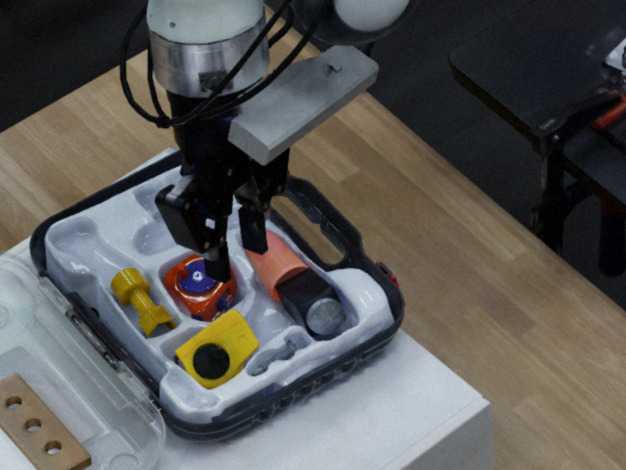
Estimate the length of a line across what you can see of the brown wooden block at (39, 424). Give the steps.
Real size ≈ 4.1 cm
Edges: (15, 445), (52, 413)
Size in the image = √((52 - 15)² + (445 - 413)²) = 49 px
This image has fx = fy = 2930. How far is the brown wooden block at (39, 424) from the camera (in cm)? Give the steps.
Depth = focal length × real size / size in the image = 2930 × 4.1 / 49 = 245.2 cm
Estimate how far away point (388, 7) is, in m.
2.092
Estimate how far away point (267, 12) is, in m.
2.927
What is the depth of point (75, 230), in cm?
254.2
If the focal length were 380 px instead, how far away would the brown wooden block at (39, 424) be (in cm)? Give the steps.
Depth = focal length × real size / size in the image = 380 × 4.1 / 49 = 31.8 cm
